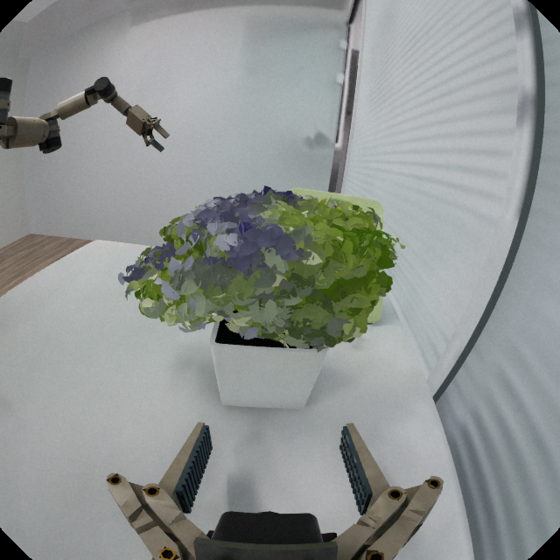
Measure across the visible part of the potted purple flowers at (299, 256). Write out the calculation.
Physical size ≈ 13.0 cm
Edge pixels: (210, 338), (356, 204)
Size in the image = √((356 − 210)² + (338 − 204)²) = 198 px
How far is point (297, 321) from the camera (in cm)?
15.2
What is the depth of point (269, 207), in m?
0.151
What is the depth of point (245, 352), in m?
0.154
